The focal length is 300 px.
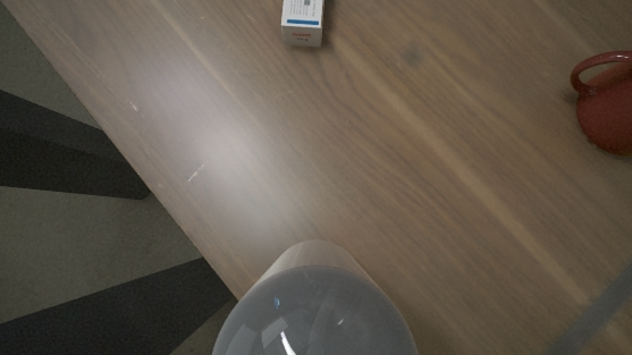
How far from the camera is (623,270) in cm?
25.1

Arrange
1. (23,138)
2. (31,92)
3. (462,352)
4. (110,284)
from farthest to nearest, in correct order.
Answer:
1. (31,92)
2. (110,284)
3. (23,138)
4. (462,352)

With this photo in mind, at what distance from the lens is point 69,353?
0.353 metres

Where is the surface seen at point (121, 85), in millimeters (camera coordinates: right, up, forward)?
(-180, 86, 281)

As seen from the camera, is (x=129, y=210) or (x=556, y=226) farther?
(x=129, y=210)

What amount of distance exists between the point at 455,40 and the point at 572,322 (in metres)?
0.267

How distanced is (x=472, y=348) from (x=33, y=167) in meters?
0.872

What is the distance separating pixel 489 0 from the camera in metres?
0.287

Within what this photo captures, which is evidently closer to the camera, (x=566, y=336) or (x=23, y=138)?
(x=566, y=336)

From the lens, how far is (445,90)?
0.275 m

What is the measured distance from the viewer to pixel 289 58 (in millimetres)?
282

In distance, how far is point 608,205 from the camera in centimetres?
25.9

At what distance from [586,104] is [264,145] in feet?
0.932

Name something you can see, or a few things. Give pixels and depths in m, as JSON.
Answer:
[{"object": "red cup", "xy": [606, 107], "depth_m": 0.239}]

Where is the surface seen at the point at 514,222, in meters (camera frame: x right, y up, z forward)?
(0.173, -0.039, 0.258)

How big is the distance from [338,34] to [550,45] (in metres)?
0.201

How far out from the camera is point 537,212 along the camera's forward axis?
0.259 metres

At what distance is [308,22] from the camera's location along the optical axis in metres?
0.254
